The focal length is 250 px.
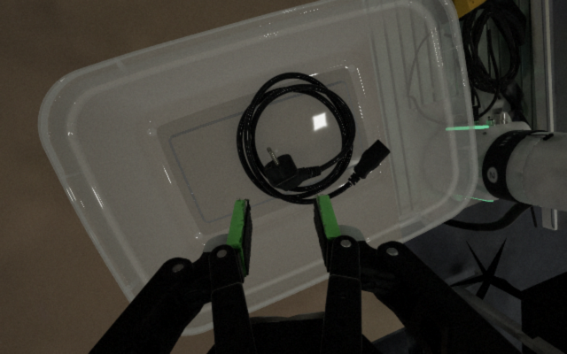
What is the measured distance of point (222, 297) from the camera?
0.298 ft

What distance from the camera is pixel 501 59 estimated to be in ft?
1.792

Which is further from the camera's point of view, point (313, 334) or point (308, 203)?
point (308, 203)

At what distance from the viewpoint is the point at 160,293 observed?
0.323 feet

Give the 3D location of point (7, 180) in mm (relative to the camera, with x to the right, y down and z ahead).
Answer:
(-286, 3, 260)

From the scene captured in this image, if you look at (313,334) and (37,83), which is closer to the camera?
(313,334)

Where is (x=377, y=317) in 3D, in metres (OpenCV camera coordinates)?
(0.150, 0.223, 0.400)

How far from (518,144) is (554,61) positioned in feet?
0.992

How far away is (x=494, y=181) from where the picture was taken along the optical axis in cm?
40.0

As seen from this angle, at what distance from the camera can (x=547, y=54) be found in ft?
1.650

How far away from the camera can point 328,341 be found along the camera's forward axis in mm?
75

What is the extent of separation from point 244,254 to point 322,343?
58 mm

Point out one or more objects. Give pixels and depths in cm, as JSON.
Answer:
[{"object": "black power cable", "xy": [283, 178], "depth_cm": 28.8}]

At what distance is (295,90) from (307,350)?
26.3cm

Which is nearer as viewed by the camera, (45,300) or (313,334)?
(313,334)

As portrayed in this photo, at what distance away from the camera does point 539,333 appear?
3.851ft

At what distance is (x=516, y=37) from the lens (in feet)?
1.700

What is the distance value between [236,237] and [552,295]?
5.558ft
